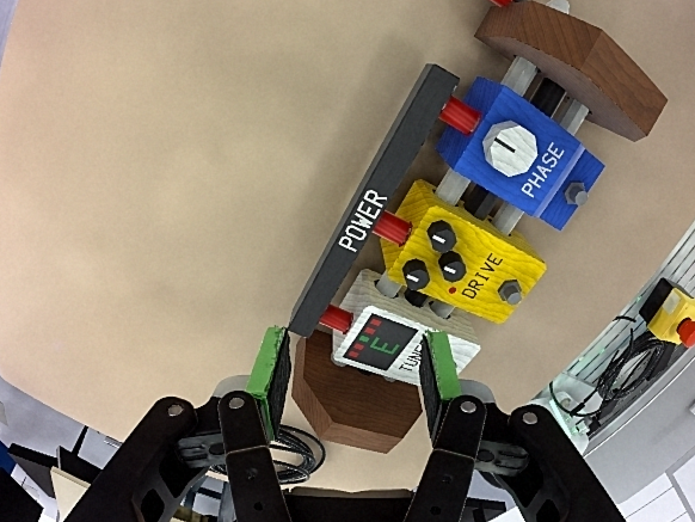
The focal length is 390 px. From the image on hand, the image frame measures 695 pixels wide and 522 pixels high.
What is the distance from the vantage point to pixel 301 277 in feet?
0.980

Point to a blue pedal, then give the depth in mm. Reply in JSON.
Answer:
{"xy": [506, 159], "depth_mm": 186}

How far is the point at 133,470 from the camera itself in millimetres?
83

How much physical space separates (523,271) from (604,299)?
0.161 meters

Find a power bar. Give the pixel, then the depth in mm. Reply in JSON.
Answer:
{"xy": [368, 215], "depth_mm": 215}

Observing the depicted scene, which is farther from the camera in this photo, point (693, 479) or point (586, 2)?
point (693, 479)

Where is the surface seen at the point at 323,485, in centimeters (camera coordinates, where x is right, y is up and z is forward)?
(-3.4, -30.6, 47.8)

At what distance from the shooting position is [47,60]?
198 mm

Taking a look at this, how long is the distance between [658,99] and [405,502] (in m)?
0.206

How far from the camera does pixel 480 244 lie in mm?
226

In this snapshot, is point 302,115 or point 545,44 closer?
point 545,44

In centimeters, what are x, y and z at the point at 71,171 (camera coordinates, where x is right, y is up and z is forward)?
(-21.1, 6.8, 24.4)

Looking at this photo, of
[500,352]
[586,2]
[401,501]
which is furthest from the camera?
[500,352]

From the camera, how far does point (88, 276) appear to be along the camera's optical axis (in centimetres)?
29.3

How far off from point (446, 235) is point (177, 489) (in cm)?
17.3

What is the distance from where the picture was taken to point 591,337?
1.144ft

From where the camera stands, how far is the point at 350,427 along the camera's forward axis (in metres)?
0.256

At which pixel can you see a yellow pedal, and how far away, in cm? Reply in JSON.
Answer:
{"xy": [432, 262], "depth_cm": 23.1}

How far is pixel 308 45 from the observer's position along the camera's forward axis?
0.212m

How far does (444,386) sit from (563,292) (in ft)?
0.833
